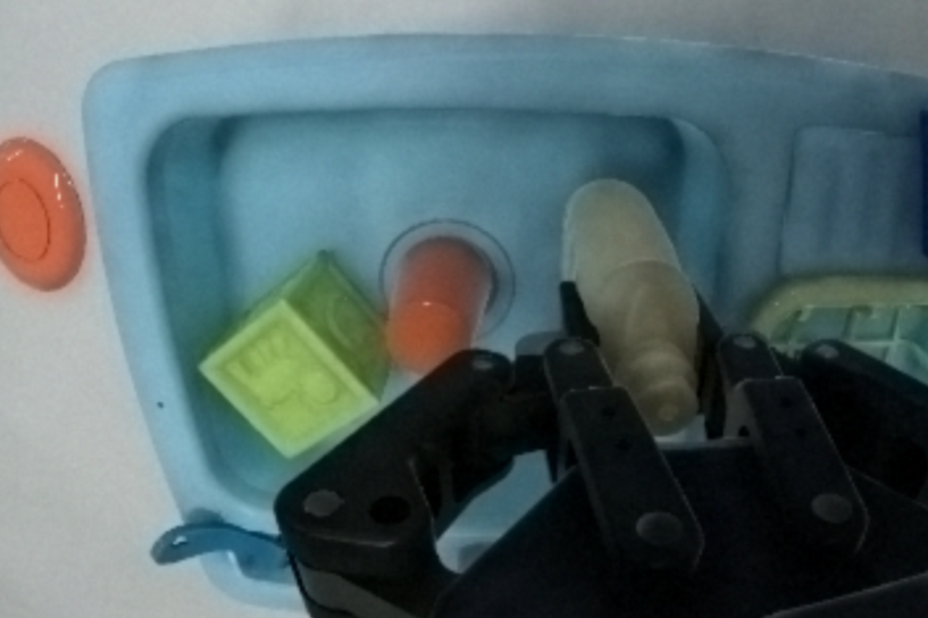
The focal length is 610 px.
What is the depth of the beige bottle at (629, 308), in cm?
14.4
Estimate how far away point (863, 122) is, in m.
0.172
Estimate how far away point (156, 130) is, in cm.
17.4
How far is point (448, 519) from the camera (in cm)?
10.7
